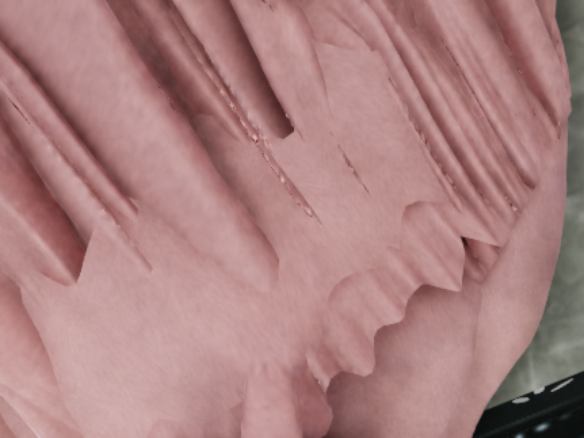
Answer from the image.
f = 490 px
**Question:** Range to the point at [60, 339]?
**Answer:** 10.2 centimeters

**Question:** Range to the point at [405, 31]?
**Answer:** 9.9 centimeters

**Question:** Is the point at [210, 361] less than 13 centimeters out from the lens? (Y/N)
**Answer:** Y

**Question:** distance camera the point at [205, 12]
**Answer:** 9.7 centimeters

